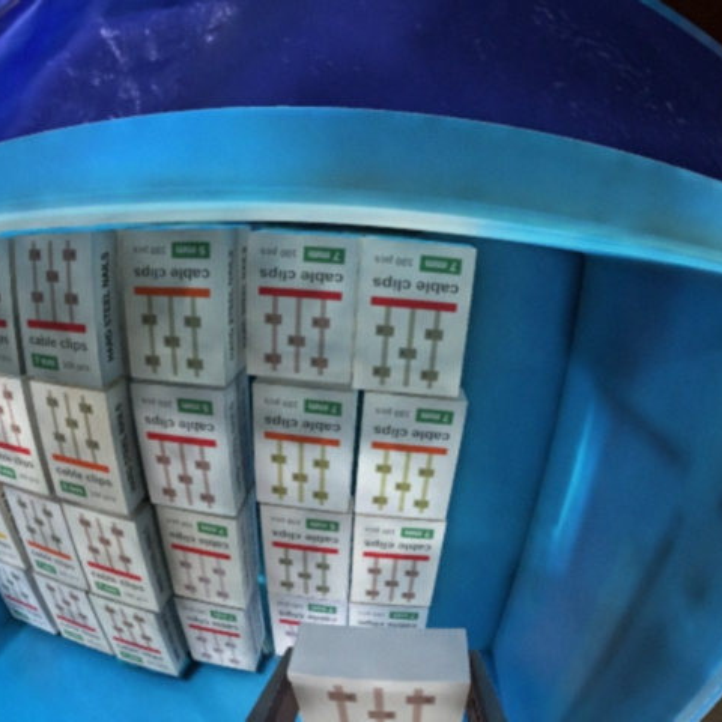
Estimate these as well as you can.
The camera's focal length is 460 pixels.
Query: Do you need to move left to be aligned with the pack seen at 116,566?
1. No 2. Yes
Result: 2
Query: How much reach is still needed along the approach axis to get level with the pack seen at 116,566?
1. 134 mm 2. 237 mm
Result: 1
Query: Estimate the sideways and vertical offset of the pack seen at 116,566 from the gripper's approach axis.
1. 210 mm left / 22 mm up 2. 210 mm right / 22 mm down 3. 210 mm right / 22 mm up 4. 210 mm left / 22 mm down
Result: 4
